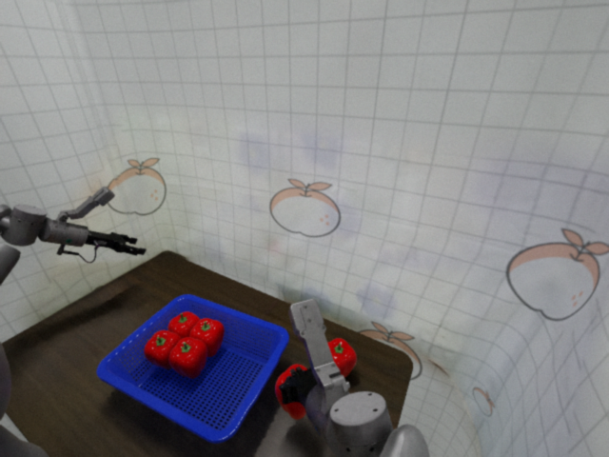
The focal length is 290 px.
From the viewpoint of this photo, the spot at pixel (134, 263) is 108.3 cm away.
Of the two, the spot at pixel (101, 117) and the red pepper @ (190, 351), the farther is the spot at pixel (101, 117).
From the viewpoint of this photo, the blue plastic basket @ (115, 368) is 63.9 cm away.
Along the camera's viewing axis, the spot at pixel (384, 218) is 72.5 cm out.
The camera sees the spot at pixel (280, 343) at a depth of 66.8 cm.
